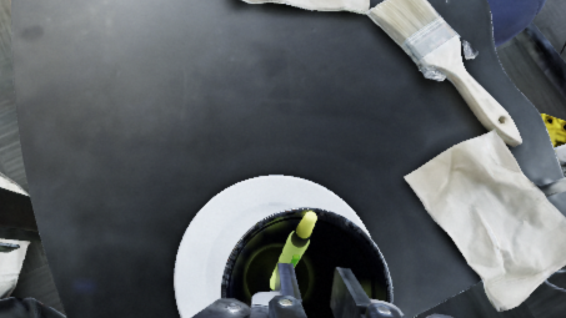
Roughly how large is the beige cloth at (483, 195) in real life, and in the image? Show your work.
Physical size ≈ 16.1 cm
Edges: (450, 147), (543, 281)
Size in pixels = √((543 - 450)² + (281 - 147)²) = 163 px
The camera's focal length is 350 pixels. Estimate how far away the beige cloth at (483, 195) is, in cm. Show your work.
Depth = focal length · physical size / size in pixels = 350 · 16.1 / 163 = 34.6 cm
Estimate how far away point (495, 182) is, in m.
0.338
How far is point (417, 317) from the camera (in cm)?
101.5
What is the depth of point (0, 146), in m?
1.050
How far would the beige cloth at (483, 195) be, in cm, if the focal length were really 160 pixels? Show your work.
Depth = focal length · physical size / size in pixels = 160 · 16.1 / 163 = 15.8 cm
